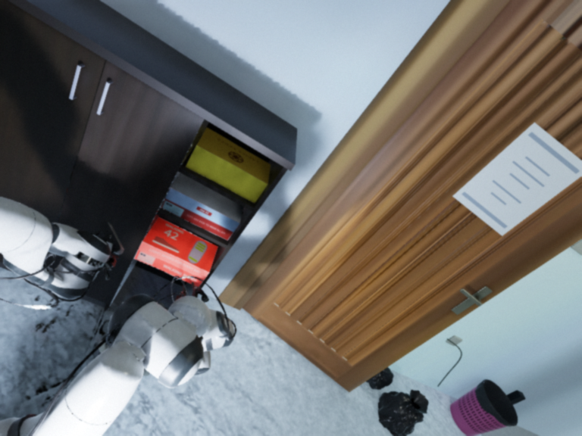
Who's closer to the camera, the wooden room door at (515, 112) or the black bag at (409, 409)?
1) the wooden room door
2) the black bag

1

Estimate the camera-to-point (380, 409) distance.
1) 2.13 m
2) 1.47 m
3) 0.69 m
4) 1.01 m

1

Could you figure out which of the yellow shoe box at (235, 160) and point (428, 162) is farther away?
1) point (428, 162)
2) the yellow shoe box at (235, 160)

1

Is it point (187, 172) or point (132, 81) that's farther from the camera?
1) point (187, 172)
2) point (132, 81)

1

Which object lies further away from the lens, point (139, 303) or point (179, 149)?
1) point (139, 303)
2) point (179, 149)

2

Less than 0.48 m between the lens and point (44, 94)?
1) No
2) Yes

1

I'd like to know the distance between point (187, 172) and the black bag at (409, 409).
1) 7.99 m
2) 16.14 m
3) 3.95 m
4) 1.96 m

4

